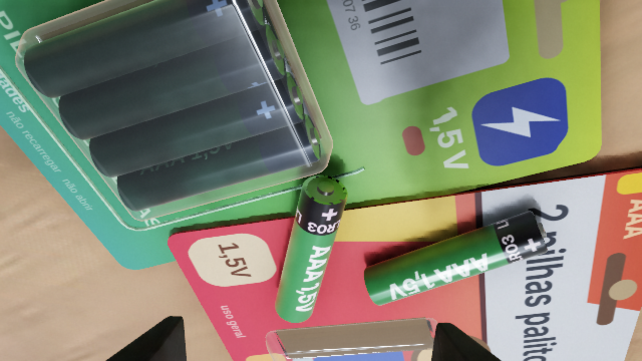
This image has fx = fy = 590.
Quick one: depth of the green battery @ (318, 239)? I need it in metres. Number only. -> 0.131
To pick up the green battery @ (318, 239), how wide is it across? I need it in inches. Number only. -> 0.4
